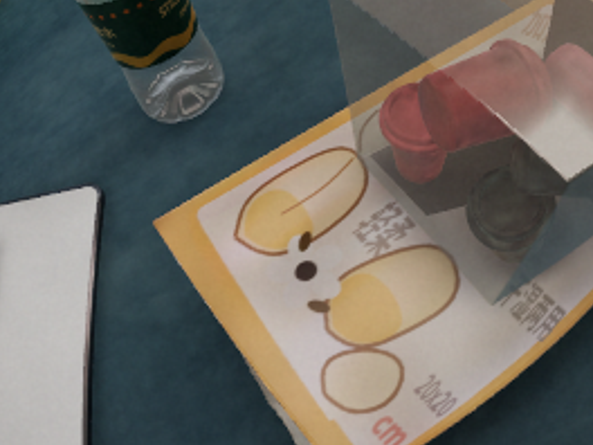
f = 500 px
The camera is separated from the white board located at 21,439 by 23 cm.
Measured in 3D, the distance from the white board located at 21,439 to the clear plastic box located at 517,147 is 28 cm.
Seen from the camera, the clear plastic box located at 517,147 lies at a depth of 9 cm.
The estimated depth of the point at 371,302 from the camera is 17 cm.
The direct distance between the point at 28,439 and the point at 371,302 works out to 21 cm.
The point at 232,203 sits 20 cm from the camera.
Looking through the camera, the point at 28,439 is about 23 cm away.
Between the point at 232,203 and the point at 457,324, the distance is 10 cm.
